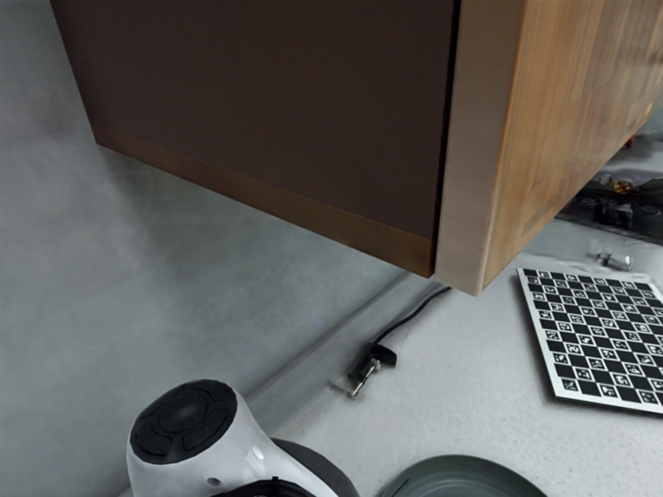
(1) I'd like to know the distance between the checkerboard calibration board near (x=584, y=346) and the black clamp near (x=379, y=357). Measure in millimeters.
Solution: ~378 mm
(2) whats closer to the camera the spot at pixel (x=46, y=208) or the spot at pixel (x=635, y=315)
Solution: the spot at pixel (x=46, y=208)
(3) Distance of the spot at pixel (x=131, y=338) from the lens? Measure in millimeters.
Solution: ~452 mm
